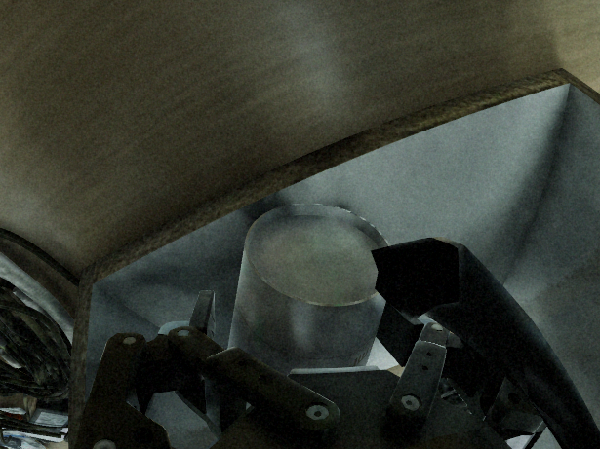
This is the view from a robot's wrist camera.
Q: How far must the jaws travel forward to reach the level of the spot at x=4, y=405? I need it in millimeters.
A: 110
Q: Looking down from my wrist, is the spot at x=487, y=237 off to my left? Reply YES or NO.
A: NO
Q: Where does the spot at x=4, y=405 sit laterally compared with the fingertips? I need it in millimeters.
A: 356 to the left
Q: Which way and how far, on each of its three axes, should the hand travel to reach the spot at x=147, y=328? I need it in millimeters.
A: 85 to the left, then 26 down, then 15 forward
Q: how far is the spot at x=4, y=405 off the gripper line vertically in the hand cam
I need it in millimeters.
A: 216 down
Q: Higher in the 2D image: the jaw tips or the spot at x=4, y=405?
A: the jaw tips
